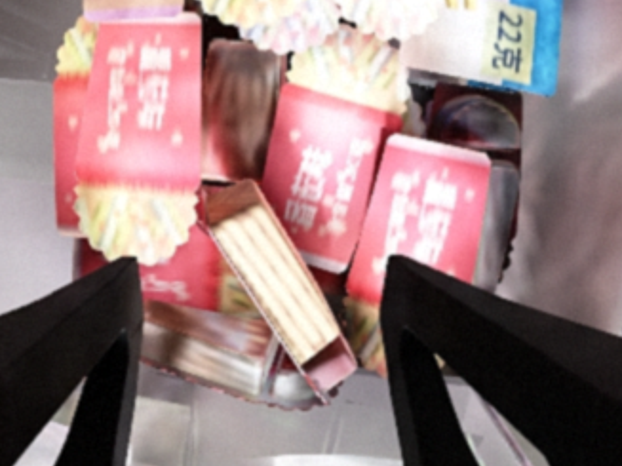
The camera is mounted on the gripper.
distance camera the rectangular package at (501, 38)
234 mm
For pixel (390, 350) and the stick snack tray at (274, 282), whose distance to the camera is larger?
the stick snack tray at (274, 282)
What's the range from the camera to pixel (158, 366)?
262 mm
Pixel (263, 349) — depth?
258 mm
